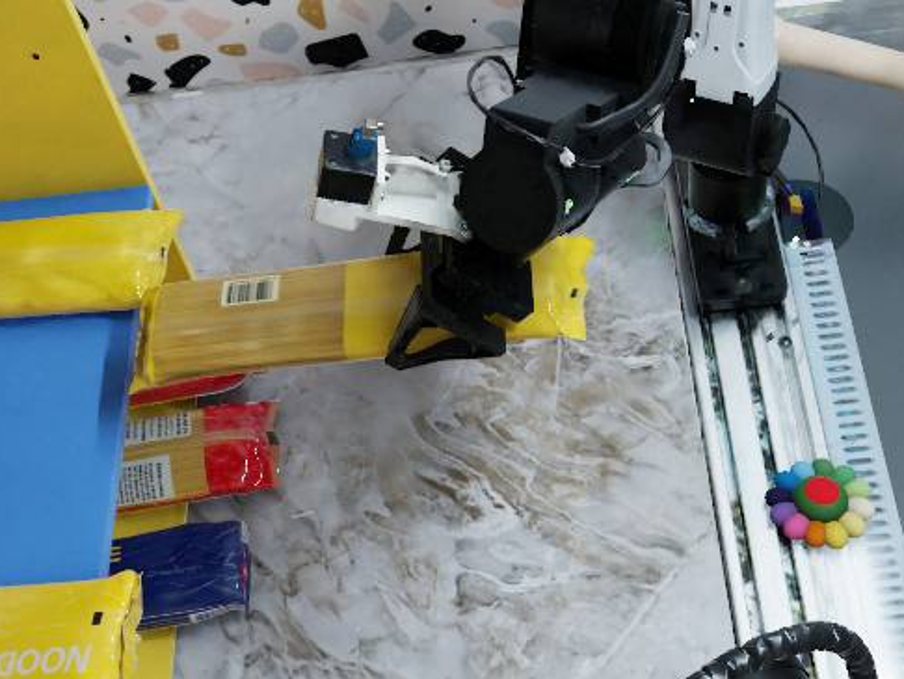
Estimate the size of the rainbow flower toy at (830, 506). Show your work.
True size ≈ 6.9 cm
Opposite edges: (775, 485), (866, 520)
Apparent size = sqrt((866 - 775)^2 + (520 - 485)^2) = 97 px
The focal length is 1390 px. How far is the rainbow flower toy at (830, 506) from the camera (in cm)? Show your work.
Distance = focal length * true size / apparent size = 1390 * 6.9 / 97 = 98.9 cm
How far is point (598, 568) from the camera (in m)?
1.003
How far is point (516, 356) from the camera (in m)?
1.111
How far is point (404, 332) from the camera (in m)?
0.838
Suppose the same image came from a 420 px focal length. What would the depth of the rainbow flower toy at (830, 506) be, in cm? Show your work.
Distance = focal length * true size / apparent size = 420 * 6.9 / 97 = 29.9 cm
